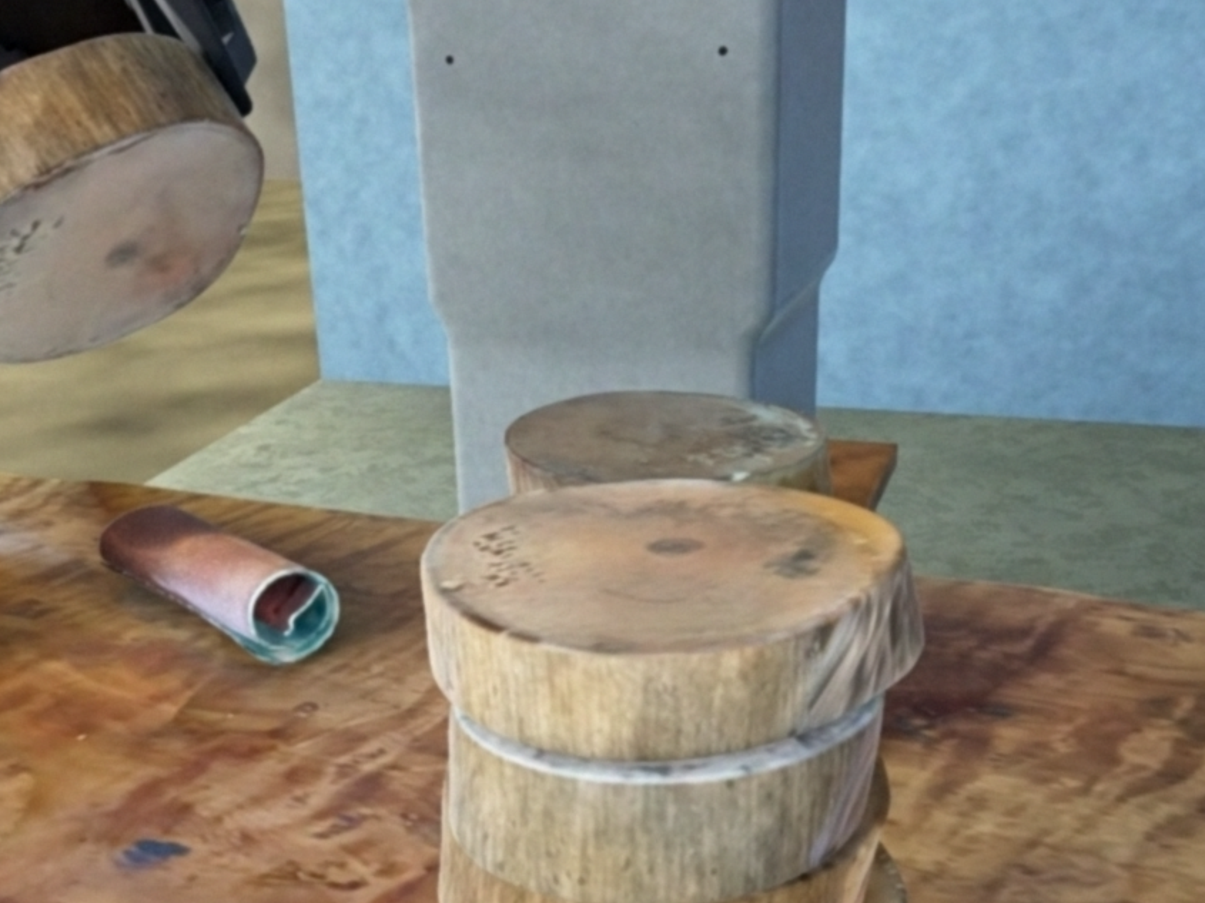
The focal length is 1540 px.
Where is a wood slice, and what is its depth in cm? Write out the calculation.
Pixel: (727, 589)
Opposite edges: (427, 638), (918, 599)
Apparent size = √((918 - 427)² + (638 - 599)²) = 493 px
Actual size ≈ 7.3 cm
Depth = focal length · actual size / apparent size = 1540 · 7.3 / 493 = 22.8 cm
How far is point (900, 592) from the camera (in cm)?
22.7
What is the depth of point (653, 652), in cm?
20.4
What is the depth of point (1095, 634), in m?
0.451
